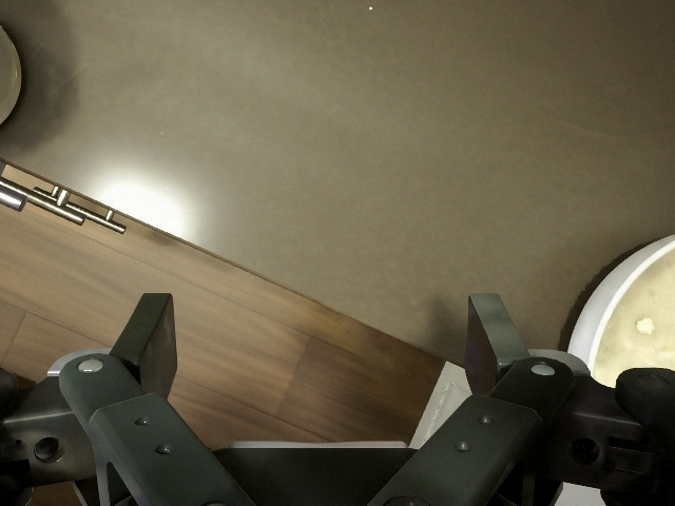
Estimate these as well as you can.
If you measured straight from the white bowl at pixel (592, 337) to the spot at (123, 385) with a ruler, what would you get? About 28.3 cm
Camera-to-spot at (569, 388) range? About 14.5 cm
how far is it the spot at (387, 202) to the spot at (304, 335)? About 94.8 cm
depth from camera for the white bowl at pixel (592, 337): About 37.6 cm
